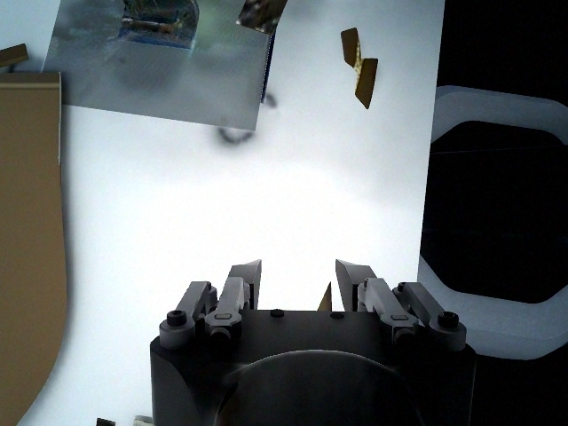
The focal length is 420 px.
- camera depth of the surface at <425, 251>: 74 cm.
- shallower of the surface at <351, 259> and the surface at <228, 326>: The surface at <228, 326>.
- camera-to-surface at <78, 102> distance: 33 cm.
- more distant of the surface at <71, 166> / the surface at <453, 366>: The surface at <71, 166>.
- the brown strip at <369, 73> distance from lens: 33 cm.
